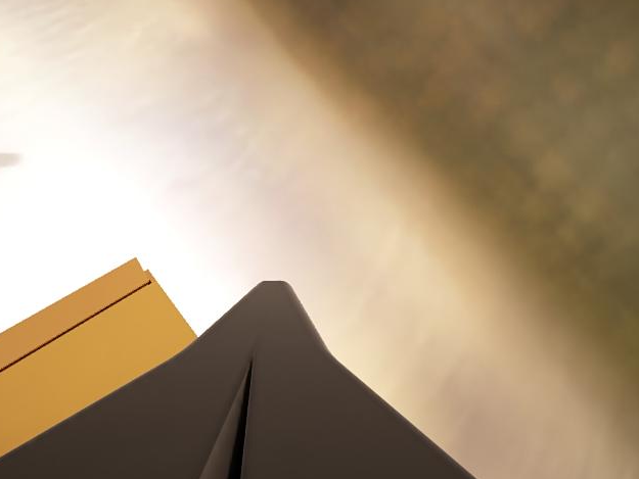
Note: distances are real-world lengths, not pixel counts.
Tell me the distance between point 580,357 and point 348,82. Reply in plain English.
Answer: approx 15.0 centimetres
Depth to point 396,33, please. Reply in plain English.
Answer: About 31.5 centimetres.
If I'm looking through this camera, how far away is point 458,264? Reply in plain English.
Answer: Looks like 26.8 centimetres.
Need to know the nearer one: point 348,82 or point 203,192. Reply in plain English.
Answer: Point 203,192 is closer.
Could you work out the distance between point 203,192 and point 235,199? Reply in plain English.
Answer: My estimate is 1.2 centimetres.
